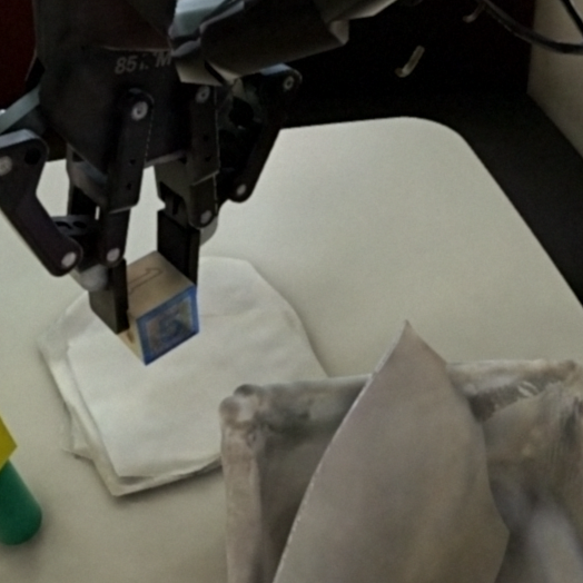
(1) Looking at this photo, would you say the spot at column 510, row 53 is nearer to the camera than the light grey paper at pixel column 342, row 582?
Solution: No
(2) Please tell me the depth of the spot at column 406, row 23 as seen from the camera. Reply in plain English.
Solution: Depth: 990 mm.
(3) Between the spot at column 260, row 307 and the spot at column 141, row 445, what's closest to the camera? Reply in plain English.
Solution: The spot at column 141, row 445 sits closer.
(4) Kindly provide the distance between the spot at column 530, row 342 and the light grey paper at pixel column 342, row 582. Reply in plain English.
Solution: Estimated: 215 mm.
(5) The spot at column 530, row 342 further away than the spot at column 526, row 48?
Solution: No
